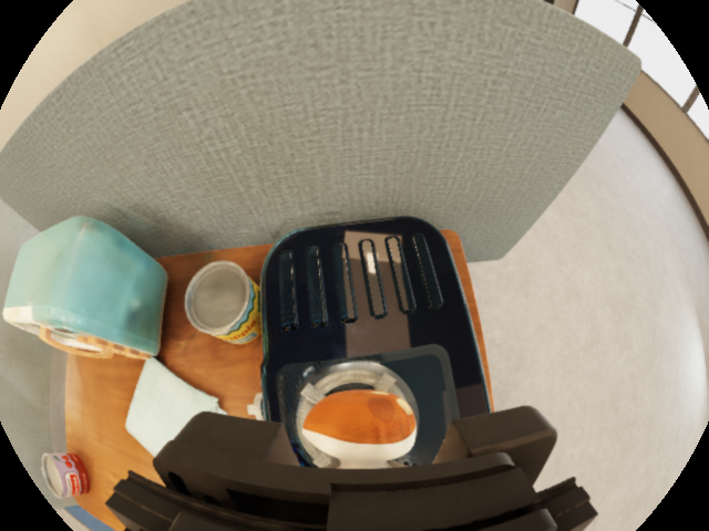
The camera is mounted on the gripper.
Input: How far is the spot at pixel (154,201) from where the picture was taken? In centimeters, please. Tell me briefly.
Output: Around 21 centimeters.
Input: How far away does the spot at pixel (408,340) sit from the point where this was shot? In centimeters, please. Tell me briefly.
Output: The depth is 19 centimeters.
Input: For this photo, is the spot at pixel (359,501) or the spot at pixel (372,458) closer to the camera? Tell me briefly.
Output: The nearer one is the spot at pixel (359,501).
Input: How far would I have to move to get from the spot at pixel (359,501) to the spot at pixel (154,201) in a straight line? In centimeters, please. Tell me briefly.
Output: Around 29 centimeters.
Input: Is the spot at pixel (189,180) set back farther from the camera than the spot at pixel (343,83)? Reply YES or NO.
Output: YES
